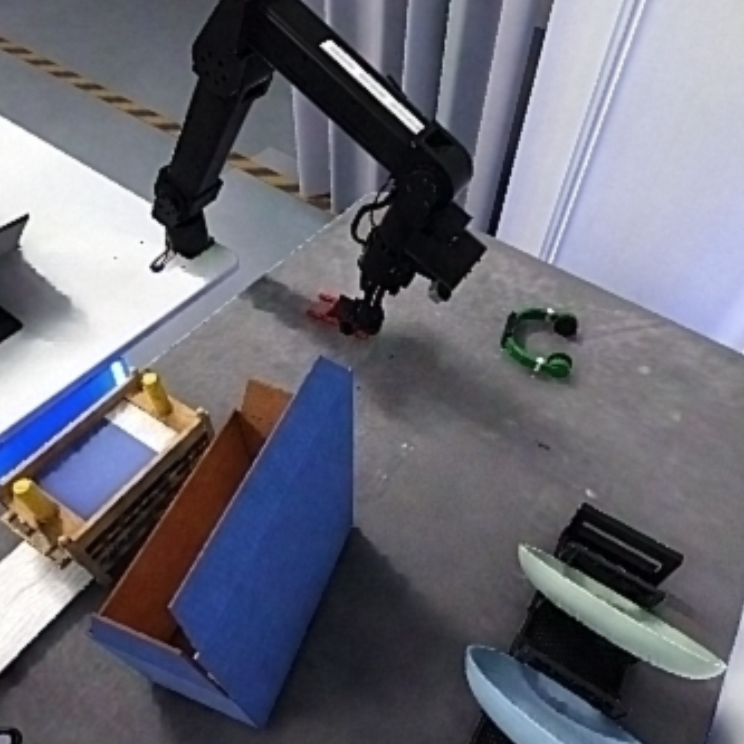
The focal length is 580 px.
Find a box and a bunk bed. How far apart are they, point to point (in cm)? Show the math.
Box: at (244, 604), depth ~ 35.7 cm
Bunk bed: at (97, 447), depth ~ 59.4 cm
Offset in the image plane ~ 23.3 cm
Depth offset = 59.4 - 35.7 = 23.7 cm
Distance = sqrt(offset in the image plane**2 + depth offset**2) = sqrt(23.3**2 + 23.7**2) = 33.2 cm
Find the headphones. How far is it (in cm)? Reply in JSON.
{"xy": [561, 365], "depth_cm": 79.1}
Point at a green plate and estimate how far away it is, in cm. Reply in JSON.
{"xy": [644, 631], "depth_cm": 43.8}
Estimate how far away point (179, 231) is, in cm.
85.4
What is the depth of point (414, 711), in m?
0.551
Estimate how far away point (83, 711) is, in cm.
52.9
